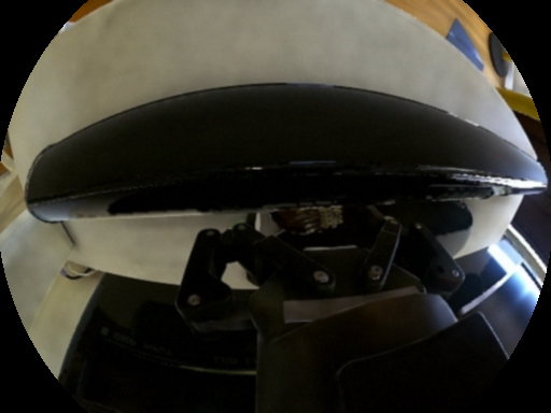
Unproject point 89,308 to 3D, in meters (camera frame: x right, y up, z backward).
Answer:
(-0.201, -0.110, -0.116)

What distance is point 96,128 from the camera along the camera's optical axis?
75 mm

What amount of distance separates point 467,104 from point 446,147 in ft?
0.536

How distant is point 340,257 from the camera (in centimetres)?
8.9

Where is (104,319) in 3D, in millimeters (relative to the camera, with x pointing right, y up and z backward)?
(-170, -113, -112)

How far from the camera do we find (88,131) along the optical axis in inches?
2.93

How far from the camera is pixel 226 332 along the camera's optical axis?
0.241 ft

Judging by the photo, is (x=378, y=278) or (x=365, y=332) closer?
(x=365, y=332)

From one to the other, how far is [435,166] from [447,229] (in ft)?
0.779

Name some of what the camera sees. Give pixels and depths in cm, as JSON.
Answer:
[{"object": "black soundbar", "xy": [354, 147], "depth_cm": 7.0}]

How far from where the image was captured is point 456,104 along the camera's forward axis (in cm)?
12.1

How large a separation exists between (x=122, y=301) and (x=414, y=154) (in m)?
0.263

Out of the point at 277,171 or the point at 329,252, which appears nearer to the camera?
the point at 277,171

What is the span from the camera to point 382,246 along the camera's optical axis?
84 mm

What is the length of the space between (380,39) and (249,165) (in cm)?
15.6

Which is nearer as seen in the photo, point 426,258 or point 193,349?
point 426,258

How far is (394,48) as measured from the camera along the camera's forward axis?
0.100 meters

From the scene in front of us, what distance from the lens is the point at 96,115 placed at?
0.109 metres
